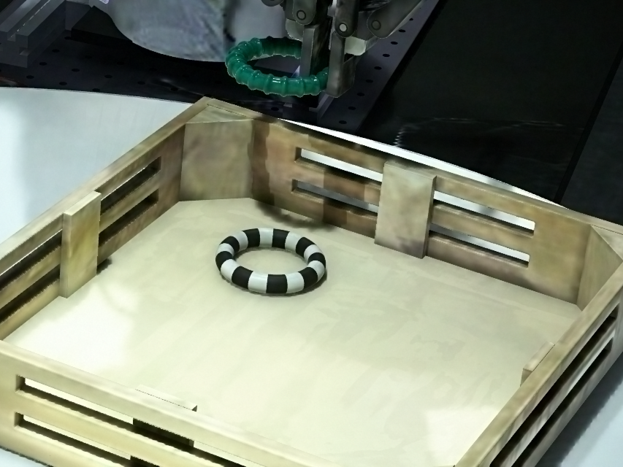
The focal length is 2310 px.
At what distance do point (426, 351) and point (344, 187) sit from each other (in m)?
0.14

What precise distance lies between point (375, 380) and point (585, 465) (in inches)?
4.67

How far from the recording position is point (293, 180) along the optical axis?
1324 millimetres

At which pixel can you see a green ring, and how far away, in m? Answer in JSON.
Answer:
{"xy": [277, 85], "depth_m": 1.227}

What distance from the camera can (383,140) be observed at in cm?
165.8

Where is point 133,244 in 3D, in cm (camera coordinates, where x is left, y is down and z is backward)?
(9.9, 0.6, -128.1)

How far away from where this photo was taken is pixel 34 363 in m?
1.07

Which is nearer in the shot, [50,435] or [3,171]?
[50,435]

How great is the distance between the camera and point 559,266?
126.4 cm

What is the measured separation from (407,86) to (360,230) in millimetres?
444

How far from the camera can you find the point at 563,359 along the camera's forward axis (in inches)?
44.13

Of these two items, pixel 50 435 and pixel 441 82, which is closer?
pixel 50 435

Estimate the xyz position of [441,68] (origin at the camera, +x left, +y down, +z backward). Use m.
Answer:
(-0.100, -0.127, -1.775)

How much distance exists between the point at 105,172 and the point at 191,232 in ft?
0.25

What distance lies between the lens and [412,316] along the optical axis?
1242mm

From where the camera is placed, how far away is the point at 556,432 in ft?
3.77

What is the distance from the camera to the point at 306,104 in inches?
64.31

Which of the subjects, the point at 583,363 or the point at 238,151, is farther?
the point at 238,151
